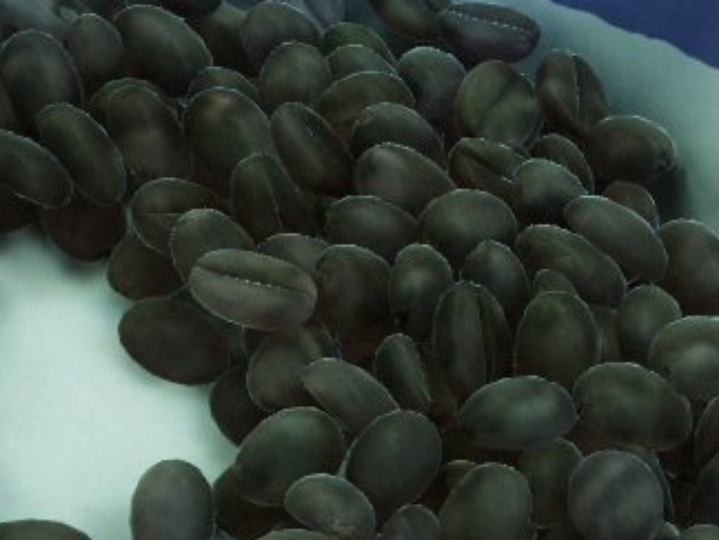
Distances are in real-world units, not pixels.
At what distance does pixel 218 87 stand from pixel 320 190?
15 mm

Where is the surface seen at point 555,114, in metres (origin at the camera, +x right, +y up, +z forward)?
(0.019, 0.015, 0.298)

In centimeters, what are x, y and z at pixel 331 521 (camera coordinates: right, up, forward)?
(-0.2, -2.1, 25.3)

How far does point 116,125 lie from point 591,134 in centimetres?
4.7

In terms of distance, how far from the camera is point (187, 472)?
26.1 centimetres

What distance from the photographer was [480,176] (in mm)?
290

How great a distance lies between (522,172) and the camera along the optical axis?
286mm

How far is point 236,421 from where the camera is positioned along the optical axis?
0.27 meters

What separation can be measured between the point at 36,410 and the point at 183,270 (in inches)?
0.72

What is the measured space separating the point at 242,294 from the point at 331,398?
0.01 meters

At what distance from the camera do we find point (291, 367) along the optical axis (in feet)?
0.89

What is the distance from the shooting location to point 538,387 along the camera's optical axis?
0.873 ft

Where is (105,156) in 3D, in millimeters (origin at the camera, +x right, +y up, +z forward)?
(-24, 11, 286)

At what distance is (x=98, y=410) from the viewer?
276 mm

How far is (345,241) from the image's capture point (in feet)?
0.92

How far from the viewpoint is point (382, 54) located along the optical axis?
306mm
